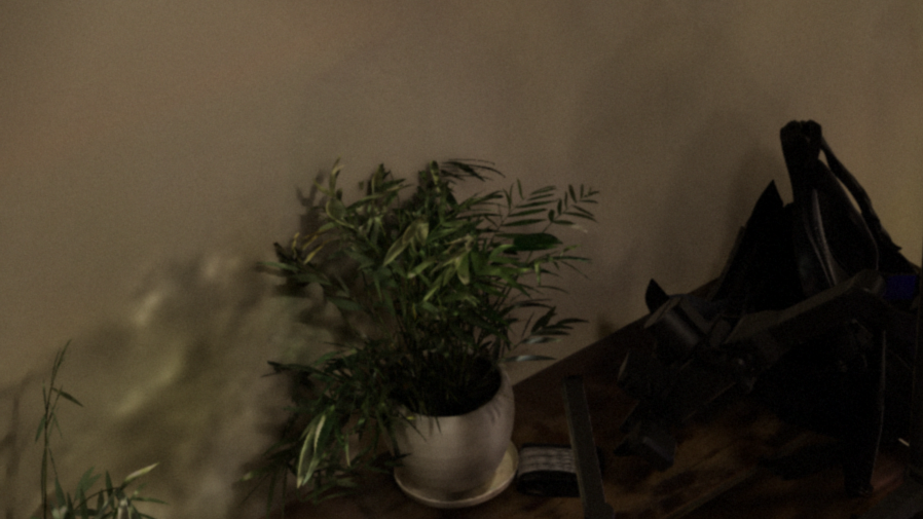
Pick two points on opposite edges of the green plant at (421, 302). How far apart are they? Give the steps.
True size ≈ 41.1 cm
Opposite edges: (406, 474), (434, 160)
Size in the image = √((434 − 406)² + (474 − 160)²) = 315 px
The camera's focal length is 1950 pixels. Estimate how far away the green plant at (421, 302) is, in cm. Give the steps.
Depth = focal length × true size ÷ size in the image = 1950 × 41.1 ÷ 315 = 254.4 cm
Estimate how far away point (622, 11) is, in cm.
261.1
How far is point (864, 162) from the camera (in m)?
3.130
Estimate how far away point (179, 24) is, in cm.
217.6
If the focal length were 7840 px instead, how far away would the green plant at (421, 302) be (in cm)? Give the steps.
Depth = focal length × true size ÷ size in the image = 7840 × 41.1 ÷ 315 = 1022.9 cm
